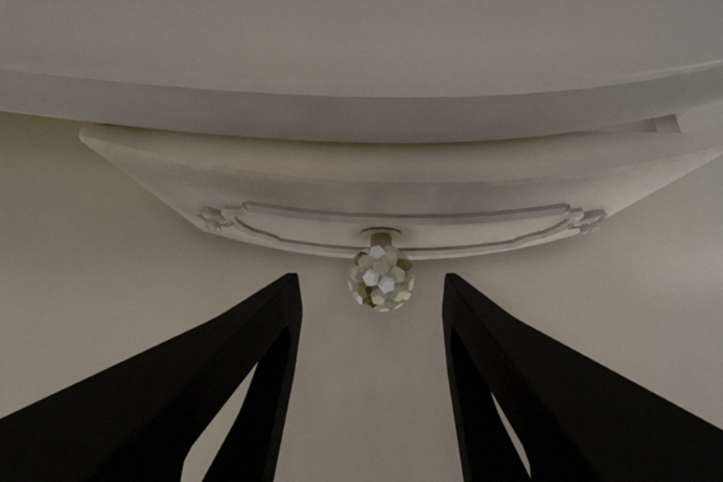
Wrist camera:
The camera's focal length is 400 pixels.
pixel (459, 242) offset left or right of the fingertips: right: 1.2 inches
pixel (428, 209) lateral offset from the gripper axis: right: 0.6 inches
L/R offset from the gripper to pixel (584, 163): right: 2.0 inches
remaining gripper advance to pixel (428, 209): 0.5 inches
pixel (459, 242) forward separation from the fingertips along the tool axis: 1.5 inches
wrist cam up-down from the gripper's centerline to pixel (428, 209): up: 0.7 inches
